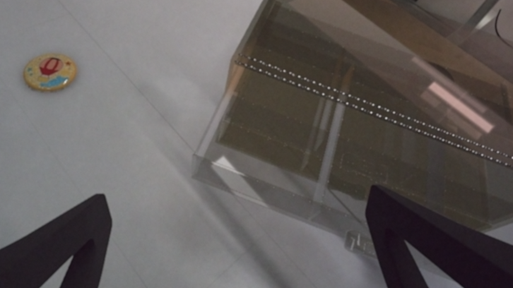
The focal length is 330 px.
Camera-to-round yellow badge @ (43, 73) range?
approximately 29.3cm

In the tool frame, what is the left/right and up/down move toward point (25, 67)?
18.6cm to the left and 2.0cm down

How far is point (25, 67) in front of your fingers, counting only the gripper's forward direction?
approximately 20.6cm

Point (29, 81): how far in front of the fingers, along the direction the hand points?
approximately 19.2cm

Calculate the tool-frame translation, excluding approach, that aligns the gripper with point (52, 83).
15.8cm to the left and 3.0cm down

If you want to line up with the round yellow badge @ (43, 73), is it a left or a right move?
left

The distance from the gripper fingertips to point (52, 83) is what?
approximately 25.1cm

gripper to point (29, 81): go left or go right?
left

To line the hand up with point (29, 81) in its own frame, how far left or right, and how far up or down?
17.8cm to the left and 2.8cm down

